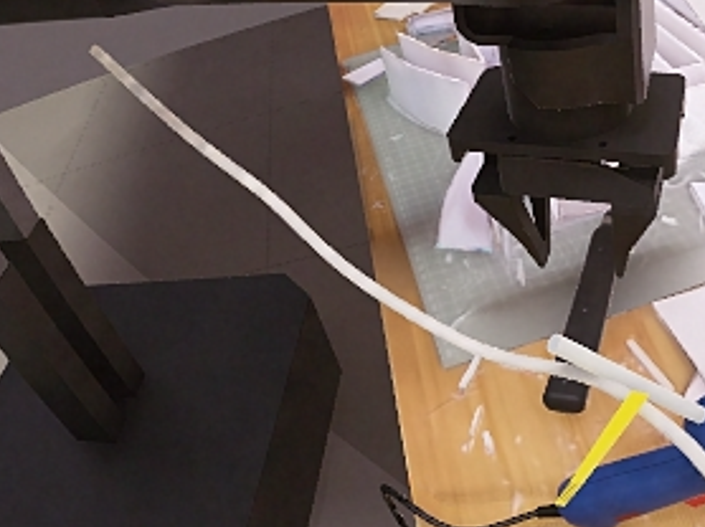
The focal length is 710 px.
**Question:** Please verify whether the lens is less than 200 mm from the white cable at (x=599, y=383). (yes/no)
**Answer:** No.

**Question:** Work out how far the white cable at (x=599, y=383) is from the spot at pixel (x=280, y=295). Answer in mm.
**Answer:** 1003

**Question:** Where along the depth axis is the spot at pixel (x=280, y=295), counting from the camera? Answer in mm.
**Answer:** 1219

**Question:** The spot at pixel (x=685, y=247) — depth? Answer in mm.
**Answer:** 431

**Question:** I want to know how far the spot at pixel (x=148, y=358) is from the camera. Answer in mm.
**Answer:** 1182

